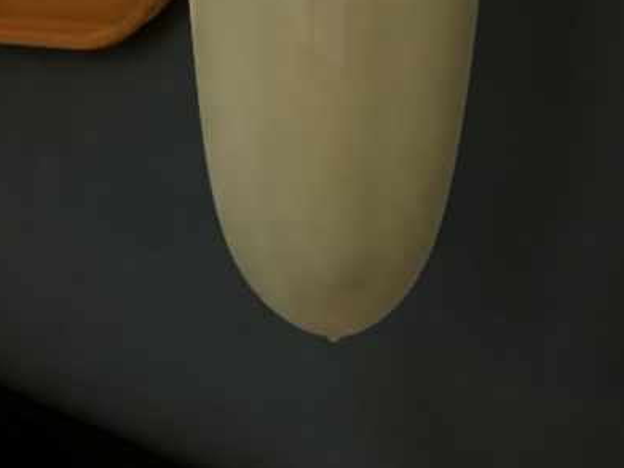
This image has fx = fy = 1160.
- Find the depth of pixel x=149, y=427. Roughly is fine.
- It's about 0.35 m away.
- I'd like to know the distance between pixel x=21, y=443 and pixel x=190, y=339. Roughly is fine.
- Looks like 0.06 m.
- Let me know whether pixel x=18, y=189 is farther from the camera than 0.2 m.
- yes
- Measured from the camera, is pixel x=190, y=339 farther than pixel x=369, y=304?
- yes
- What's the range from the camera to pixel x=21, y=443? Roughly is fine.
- Somewhere near 0.34 m.
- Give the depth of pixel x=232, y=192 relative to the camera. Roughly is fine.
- Its depth is about 0.15 m.
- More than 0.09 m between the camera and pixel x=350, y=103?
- yes
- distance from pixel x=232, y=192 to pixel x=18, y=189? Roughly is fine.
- Around 0.22 m.
